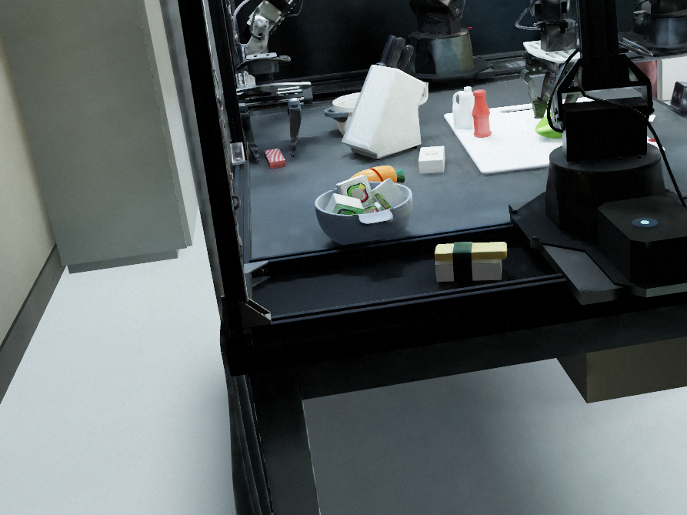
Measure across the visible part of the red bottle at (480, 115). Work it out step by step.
True span ≈ 7.7 cm
Opposite edges: (479, 90), (482, 137)
Span in the image = √((482 - 479)² + (137 - 90)²) = 47 px
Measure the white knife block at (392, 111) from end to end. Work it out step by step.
True span ≈ 14.2 cm
Opposite edges: (375, 158), (407, 74)
Span in the image = √((407 - 375)² + (158 - 74)²) = 90 px
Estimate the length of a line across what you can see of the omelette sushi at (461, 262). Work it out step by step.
True span ≈ 7.2 cm
Opposite edges: (435, 262), (501, 262)
Span in the image = 501 - 435 = 66 px
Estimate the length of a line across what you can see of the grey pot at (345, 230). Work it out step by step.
True span ≈ 11.5 cm
Opposite edges: (317, 218), (412, 210)
Span in the image = √((412 - 317)² + (218 - 210)²) = 95 px
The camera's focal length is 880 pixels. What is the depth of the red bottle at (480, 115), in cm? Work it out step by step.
Depth = focal length · true span / span in the image = 880 · 7.7 / 47 = 144.2 cm
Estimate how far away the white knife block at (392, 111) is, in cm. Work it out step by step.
Depth = focal length · true span / span in the image = 880 · 14.2 / 90 = 138.8 cm
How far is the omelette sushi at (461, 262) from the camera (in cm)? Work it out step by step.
Depth = focal length · true span / span in the image = 880 · 7.2 / 66 = 96.0 cm
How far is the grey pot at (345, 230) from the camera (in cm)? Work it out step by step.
Depth = focal length · true span / span in the image = 880 · 11.5 / 95 = 106.5 cm
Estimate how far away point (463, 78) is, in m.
1.793
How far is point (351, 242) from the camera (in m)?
1.047
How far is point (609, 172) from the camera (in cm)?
94.3
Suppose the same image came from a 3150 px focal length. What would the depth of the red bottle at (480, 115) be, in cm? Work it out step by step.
Depth = focal length · true span / span in the image = 3150 · 7.7 / 47 = 516.1 cm
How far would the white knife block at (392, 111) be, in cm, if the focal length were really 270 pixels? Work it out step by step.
Depth = focal length · true span / span in the image = 270 · 14.2 / 90 = 42.6 cm
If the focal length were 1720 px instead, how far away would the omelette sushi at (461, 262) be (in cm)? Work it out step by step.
Depth = focal length · true span / span in the image = 1720 · 7.2 / 66 = 187.6 cm
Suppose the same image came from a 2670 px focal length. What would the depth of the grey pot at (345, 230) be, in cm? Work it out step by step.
Depth = focal length · true span / span in the image = 2670 · 11.5 / 95 = 323.2 cm
